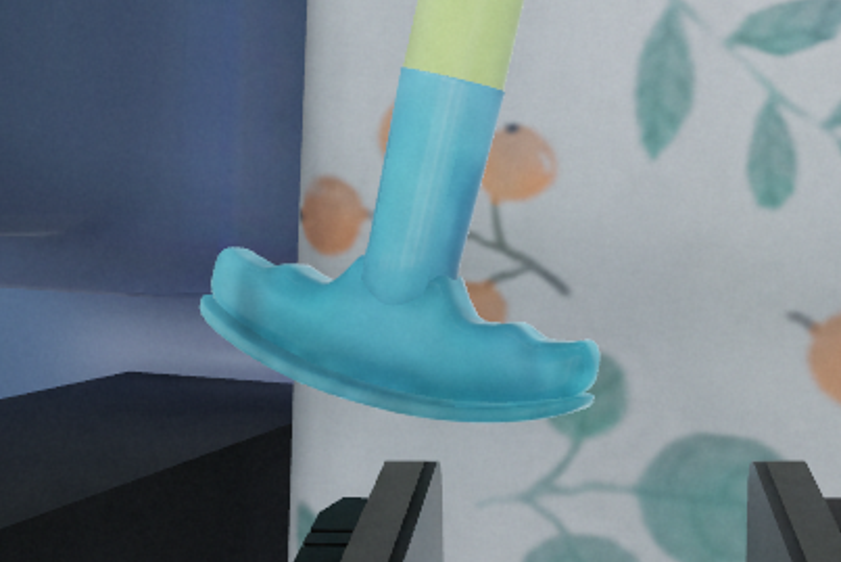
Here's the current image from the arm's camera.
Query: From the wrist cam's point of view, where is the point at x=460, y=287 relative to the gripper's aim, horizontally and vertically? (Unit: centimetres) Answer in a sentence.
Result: Along its own axes, the gripper should go toward the point at x=460, y=287 by 2.3 cm left and 1.5 cm up.
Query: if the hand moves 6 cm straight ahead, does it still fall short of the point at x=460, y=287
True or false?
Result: true
